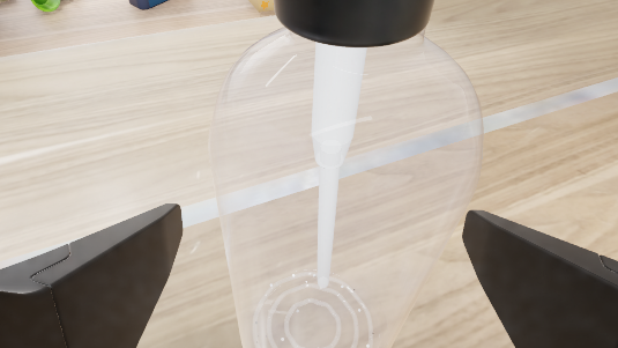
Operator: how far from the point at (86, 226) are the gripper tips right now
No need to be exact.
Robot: 18 centimetres
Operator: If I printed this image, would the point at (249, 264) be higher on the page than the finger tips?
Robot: no
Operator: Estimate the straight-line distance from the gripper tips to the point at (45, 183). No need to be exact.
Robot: 22 centimetres
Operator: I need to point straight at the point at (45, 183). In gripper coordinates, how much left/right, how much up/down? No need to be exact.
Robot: 18 centimetres left, then 4 centimetres down
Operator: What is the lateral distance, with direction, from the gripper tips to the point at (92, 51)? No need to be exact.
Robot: 22 centimetres left
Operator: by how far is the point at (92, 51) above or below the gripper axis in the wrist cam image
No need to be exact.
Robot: 3 centimetres up
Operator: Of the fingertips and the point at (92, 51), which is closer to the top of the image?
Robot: the point at (92, 51)
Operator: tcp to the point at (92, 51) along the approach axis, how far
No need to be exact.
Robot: 30 centimetres
